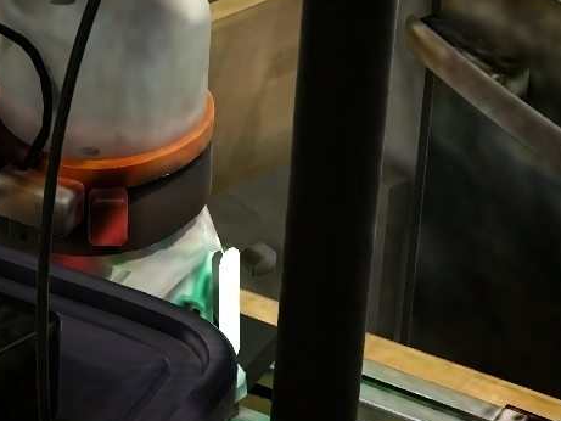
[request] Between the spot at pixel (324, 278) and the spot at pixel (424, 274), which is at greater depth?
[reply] spot at pixel (424, 274)
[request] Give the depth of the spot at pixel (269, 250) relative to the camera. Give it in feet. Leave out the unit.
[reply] 6.4
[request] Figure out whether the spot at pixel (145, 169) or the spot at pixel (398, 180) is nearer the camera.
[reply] spot at pixel (145, 169)
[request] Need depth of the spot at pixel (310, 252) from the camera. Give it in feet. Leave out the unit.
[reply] 3.0
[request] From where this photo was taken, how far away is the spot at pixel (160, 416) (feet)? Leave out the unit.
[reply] 3.9
